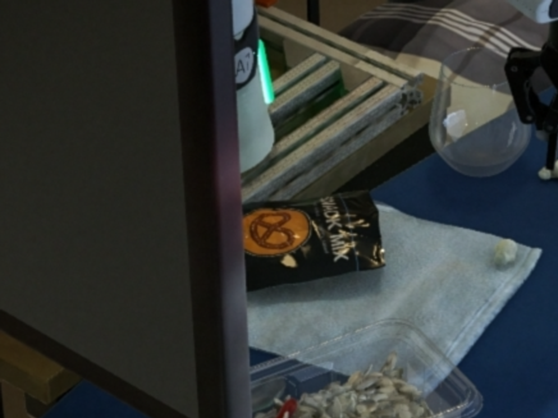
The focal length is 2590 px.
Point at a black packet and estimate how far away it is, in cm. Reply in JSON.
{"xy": [283, 249], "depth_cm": 223.0}
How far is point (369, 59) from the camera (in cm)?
263.7
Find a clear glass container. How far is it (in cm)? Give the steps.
Location: (470, 137)
Edge pixels: (454, 52), (494, 175)
Apparent span = √((494 - 454)² + (175 - 52)²) = 129 px
True span ≈ 11.7 cm
Distance from the camera = focal length × true span / apparent span = 2590 × 11.7 / 129 = 234.9 cm
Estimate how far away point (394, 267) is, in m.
2.255
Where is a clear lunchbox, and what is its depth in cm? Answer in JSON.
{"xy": [417, 368], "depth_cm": 206.8}
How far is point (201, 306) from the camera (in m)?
1.202
